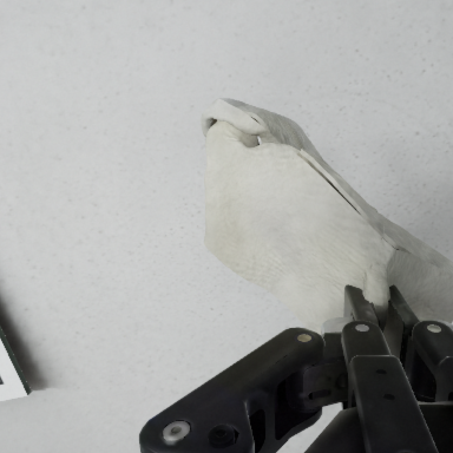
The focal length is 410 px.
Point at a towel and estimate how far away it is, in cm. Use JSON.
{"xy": [320, 247], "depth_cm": 16.7}
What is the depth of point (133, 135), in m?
0.329
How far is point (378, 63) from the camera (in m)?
0.301
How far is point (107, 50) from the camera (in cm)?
30.8
